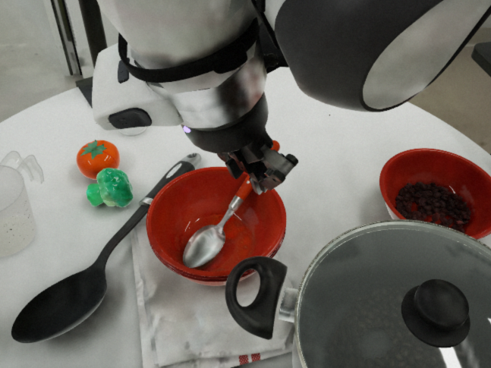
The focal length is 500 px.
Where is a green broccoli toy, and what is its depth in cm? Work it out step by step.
Position in the image: (111, 193)
Edges: (87, 186), (132, 187)
Span in pixels = √((132 - 87)² + (187 - 186)²) = 45 px
Real span ≈ 5.8 cm
Distance = focal length · real span / span in pixels = 500 · 5.8 / 45 = 64.4 cm
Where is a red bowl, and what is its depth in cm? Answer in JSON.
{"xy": [486, 190], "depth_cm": 68.0}
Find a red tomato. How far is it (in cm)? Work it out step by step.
Position in the image: (109, 156)
Edges: (78, 168), (117, 148)
Span in pixels = √((117 - 78)² + (168 - 148)²) = 44 px
Real span ≈ 5.9 cm
Distance = focal length · real span / span in pixels = 500 · 5.9 / 44 = 67.0 cm
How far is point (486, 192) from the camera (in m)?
0.68
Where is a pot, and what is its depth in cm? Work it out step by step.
Position in the image: (259, 316)
Edges: (244, 330), (261, 255)
Span in pixels = √((261 - 244)² + (330 - 255)²) = 77 px
Real span ≈ 7.6 cm
Distance = focal length · real span / span in pixels = 500 · 7.6 / 77 = 49.4 cm
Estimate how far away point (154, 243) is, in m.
0.55
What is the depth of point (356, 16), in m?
0.22
